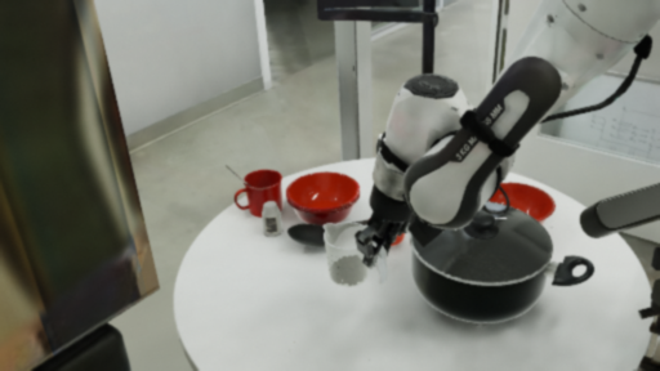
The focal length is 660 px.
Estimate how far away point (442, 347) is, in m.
1.11
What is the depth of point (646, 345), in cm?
108.8
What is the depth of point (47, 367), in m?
0.84
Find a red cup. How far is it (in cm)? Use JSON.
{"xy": [263, 193], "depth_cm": 145.0}
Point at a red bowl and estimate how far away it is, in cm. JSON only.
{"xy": [329, 193], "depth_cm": 151.5}
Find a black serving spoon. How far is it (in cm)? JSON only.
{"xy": [307, 233], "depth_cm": 139.1}
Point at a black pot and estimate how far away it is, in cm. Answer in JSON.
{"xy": [530, 290], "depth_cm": 109.8}
